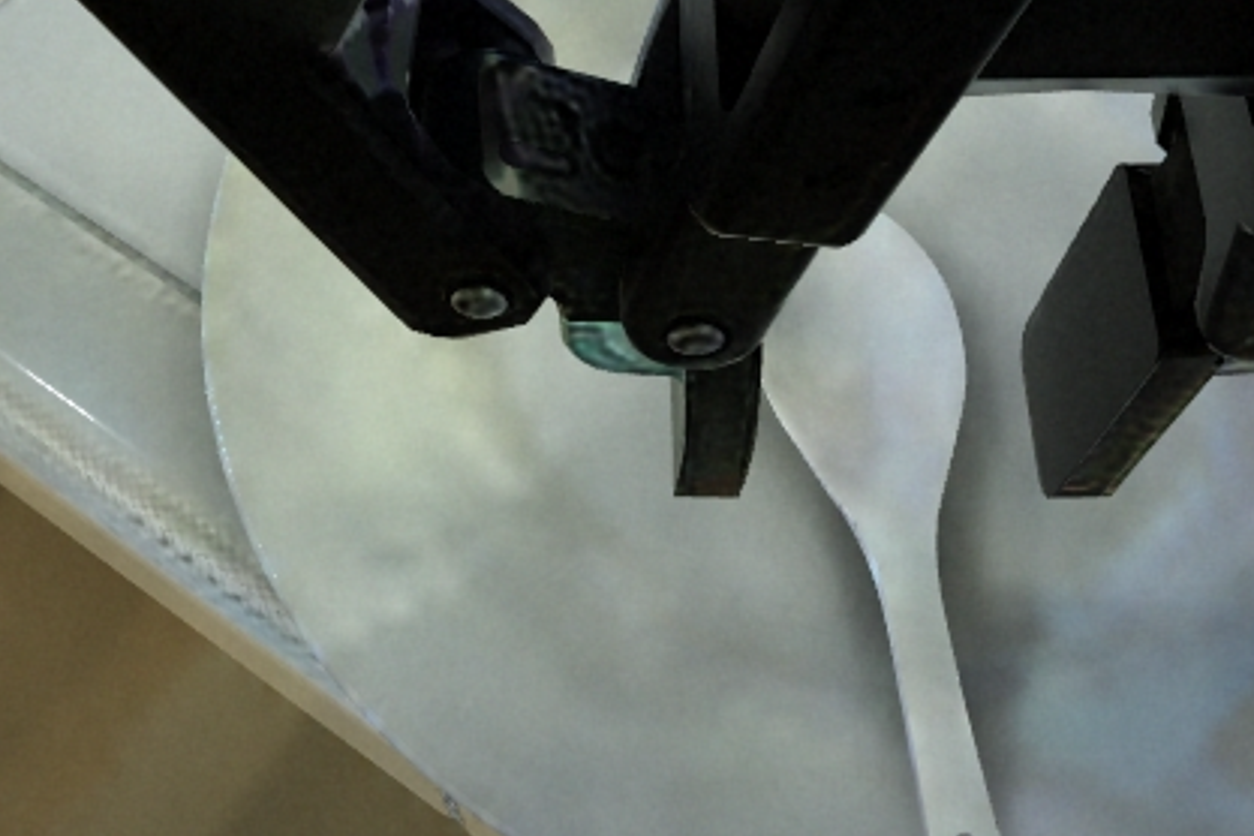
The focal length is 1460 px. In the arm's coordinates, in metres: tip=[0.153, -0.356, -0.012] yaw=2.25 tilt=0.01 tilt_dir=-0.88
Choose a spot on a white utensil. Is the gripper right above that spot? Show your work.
White utensil: at (891, 344)
Going straight down, the gripper lands at: (821, 583)
Error right in the picture ≈ 0.014 m
Error up in the picture ≈ 0.040 m
Picture right, in the arm's axes = (cos(yaw), sin(yaw)) = (cos(2.25), sin(2.25)) = (-0.628, 0.778)
Picture up, in the arm's axes = (-sin(yaw), cos(yaw)) = (-0.778, -0.628)
Move = error right × picture right + error up × picture up = 0.014 × (-0.628, 0.778) + 0.040 × (-0.778, -0.628) = (-0.040, -0.014) m
Target = tip + move = (0.153, -0.356) + (-0.040, -0.014) = (0.113, -0.370) m
Distance to move = √((-0.040)² + (-0.014)²) = 0.042 m
Lined up (within 0.02 m)? 0.042 ≥ 0.02, so no
